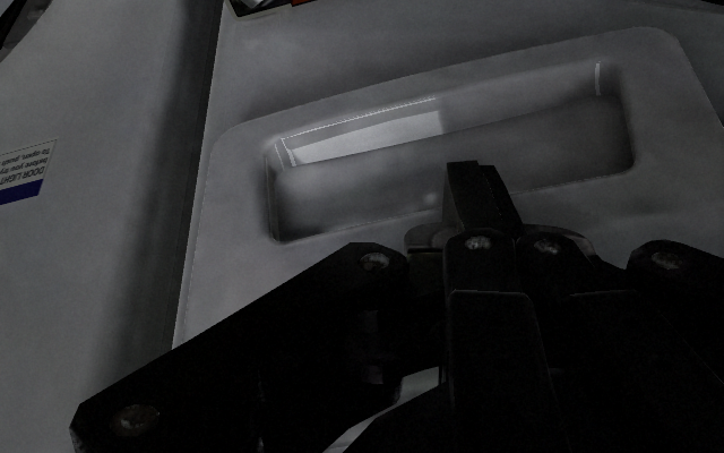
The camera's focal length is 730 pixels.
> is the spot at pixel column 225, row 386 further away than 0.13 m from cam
nope
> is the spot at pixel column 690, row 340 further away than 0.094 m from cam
yep
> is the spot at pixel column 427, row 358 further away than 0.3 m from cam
nope
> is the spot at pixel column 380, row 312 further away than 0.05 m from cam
yep
